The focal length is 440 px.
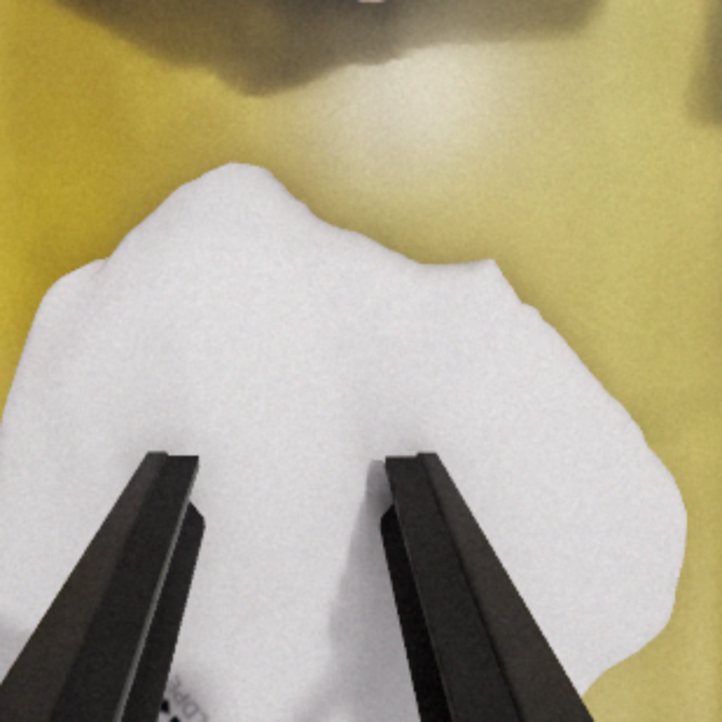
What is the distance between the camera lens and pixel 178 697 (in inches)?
4.69

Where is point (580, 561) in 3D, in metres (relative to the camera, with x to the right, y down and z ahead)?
(0.053, 0.049, 0.135)

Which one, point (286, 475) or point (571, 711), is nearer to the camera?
point (571, 711)

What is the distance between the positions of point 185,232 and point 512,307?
0.088 m

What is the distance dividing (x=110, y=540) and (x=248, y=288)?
0.060m

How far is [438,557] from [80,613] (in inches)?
2.29

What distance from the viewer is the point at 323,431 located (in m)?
0.117

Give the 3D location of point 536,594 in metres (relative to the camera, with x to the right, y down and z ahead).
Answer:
(0.041, 0.057, 0.133)

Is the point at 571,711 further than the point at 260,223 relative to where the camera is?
No

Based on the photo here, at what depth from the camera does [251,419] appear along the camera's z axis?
111mm

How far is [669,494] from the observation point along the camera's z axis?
0.144 meters

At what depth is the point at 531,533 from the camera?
0.424 feet

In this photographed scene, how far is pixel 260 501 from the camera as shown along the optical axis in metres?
0.116

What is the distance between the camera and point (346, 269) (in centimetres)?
11.5

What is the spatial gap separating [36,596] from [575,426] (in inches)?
5.78

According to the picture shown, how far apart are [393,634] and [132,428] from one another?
0.272ft

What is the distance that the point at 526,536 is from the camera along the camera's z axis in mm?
129

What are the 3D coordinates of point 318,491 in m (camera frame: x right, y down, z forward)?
(-0.014, 0.031, 0.118)

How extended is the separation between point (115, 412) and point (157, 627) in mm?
46

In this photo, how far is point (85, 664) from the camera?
0.062 meters
